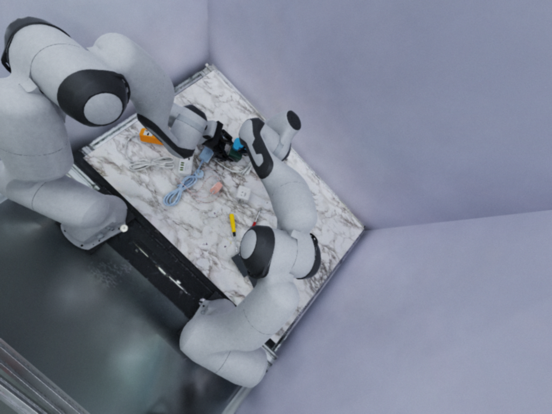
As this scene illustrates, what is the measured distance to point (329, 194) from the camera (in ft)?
3.942

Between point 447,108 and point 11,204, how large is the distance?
1.429 meters

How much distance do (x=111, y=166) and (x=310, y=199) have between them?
85.9 centimetres

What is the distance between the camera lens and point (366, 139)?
33.01 inches

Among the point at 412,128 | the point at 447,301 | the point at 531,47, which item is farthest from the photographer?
the point at 412,128

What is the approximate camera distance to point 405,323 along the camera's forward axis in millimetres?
654

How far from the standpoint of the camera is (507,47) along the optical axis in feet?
1.463

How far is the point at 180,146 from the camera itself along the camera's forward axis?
76.5cm

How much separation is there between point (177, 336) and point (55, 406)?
414 mm

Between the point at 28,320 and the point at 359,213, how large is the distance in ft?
4.554

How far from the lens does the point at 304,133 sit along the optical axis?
105.8 centimetres

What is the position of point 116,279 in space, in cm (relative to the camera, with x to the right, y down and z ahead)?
(-60.9, 27.6, 88.7)

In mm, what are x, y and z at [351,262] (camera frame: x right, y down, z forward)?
(369, 272, 1134)

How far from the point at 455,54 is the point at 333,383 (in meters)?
0.897

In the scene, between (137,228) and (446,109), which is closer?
(446,109)

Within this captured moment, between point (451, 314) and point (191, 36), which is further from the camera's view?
point (191, 36)

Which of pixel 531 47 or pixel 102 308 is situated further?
pixel 102 308

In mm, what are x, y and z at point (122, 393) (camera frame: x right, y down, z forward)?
(-548, 668, 833)

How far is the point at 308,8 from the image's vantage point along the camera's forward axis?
0.657 metres

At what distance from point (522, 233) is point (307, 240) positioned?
554mm

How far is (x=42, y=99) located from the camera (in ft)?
1.344

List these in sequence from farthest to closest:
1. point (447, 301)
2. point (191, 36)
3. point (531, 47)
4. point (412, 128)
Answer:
point (191, 36), point (412, 128), point (447, 301), point (531, 47)

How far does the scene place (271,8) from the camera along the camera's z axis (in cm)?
73.6
